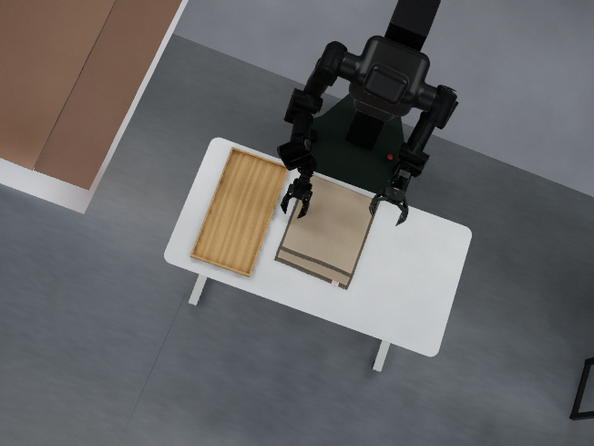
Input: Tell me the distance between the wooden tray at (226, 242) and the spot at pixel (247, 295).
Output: 0.81 metres
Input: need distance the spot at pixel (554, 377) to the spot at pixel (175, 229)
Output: 2.13 metres
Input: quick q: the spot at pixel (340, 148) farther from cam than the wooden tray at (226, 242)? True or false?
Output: true
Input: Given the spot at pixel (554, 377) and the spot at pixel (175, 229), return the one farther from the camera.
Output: the spot at pixel (554, 377)
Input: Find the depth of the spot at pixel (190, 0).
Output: 4.57 metres
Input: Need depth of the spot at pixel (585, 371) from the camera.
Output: 4.17 metres
